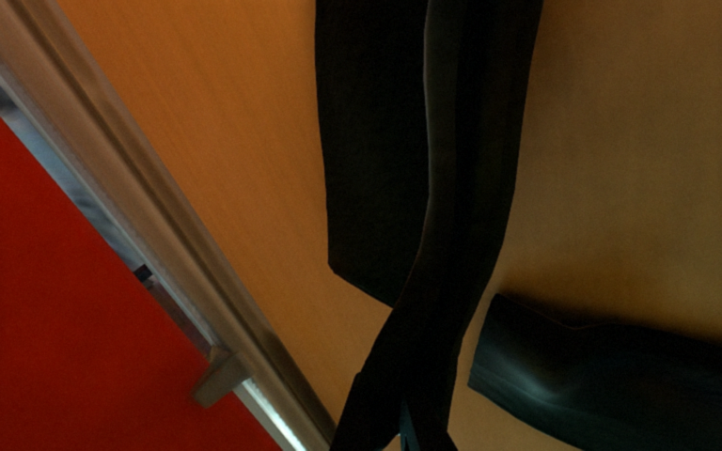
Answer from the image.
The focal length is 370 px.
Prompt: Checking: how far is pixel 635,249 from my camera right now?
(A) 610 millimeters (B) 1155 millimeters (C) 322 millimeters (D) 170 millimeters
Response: (D)

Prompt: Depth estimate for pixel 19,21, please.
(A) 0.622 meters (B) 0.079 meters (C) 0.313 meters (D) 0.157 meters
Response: (C)

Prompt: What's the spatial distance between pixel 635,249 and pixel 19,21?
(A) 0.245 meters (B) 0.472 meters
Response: (B)

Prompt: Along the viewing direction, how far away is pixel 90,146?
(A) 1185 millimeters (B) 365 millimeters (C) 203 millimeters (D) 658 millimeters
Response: (B)

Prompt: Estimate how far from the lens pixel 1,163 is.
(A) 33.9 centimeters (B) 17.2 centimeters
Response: (A)

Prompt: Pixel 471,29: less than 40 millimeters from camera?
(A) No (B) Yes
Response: (A)

